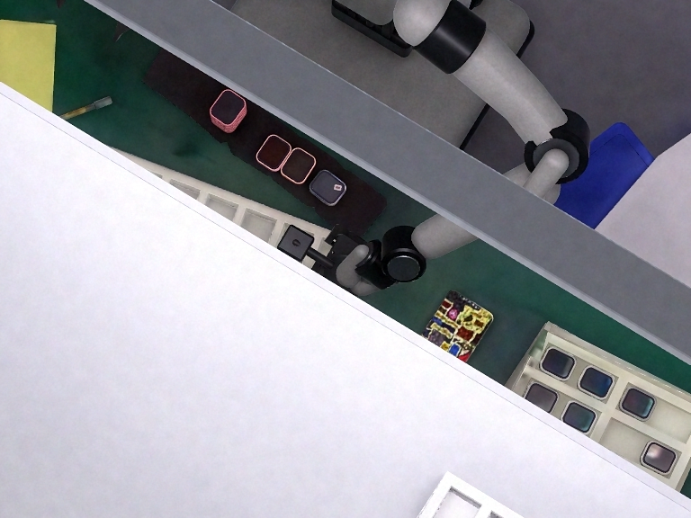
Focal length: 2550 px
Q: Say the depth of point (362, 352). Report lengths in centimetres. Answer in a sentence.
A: I'd estimate 341 cm.
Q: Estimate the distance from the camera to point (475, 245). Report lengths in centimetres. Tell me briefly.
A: About 391 cm.
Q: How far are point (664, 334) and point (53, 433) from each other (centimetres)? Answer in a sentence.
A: My estimate is 96 cm.
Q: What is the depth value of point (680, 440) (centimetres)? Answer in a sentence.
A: I'd say 378 cm.
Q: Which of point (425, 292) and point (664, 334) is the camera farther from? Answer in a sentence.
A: Point (425, 292) is deeper.
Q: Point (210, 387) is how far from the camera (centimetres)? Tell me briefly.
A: About 340 cm from the camera.
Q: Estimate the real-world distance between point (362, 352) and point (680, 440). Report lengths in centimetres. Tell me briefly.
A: About 62 cm, straight-line.
